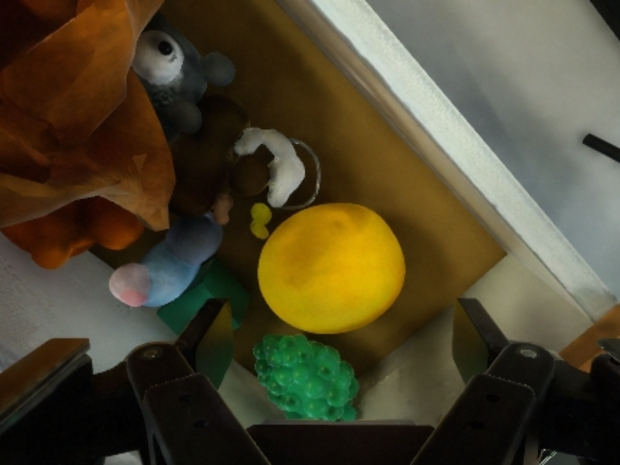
In this image, the depth of the green toy grapes located at column 295, row 390 is roughly 23.4 centimeters.
Straight-line distance, the dark brown plush toy located at column 199, row 187 to the green toy grapes located at column 295, row 390: 11.0 centimeters.
From the viewpoint of this photo, the blue plush toy located at column 146, row 278 is 20.4 centimeters away.
The Euclidean distance from the yellow round toy located at column 344, row 272 to the blue plush toy located at column 146, row 278 measures 8.4 centimeters.
The yellow round toy located at column 344, row 272 is at a depth of 18.9 centimeters.
Weighing point column 604, row 347 against the dark brown plush toy located at column 199, row 187 for camera distance, the nearer is point column 604, row 347.
Looking at point column 259, row 172 and point column 452, row 41, the one further back is point column 452, row 41.
The distance from the camera to point column 583, row 409 is 10.0 centimeters.
